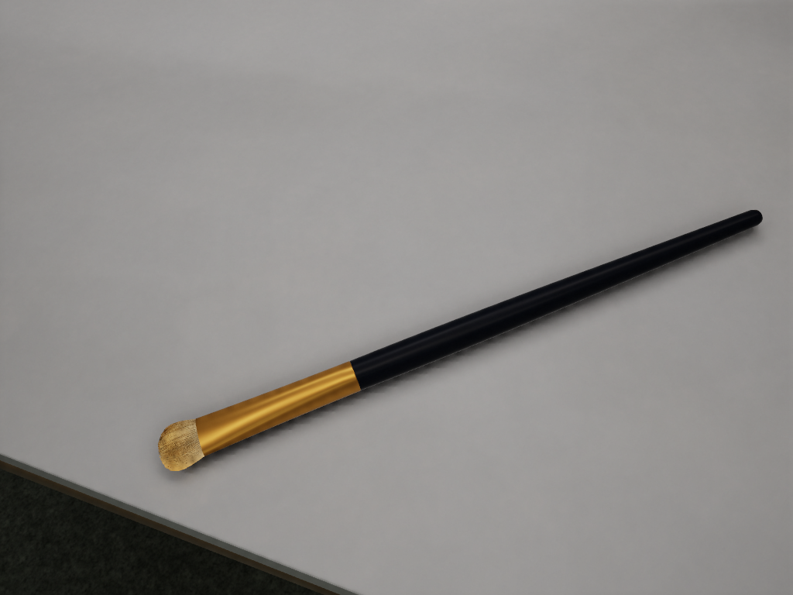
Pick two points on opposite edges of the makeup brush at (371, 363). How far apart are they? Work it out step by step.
Physical size ≈ 12.0 cm
Edges: (158, 454), (642, 249)
Size in the image = √((642 − 158)² + (454 − 249)²) = 526 px
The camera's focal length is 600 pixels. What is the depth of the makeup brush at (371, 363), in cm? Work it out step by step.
Depth = focal length × physical size / size in the image = 600 × 12.0 / 526 = 13.7 cm
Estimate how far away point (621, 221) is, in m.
0.158
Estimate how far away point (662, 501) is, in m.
0.119
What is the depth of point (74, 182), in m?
0.183
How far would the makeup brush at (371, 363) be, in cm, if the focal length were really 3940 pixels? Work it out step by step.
Depth = focal length × physical size / size in the image = 3940 × 12.0 / 526 = 89.9 cm
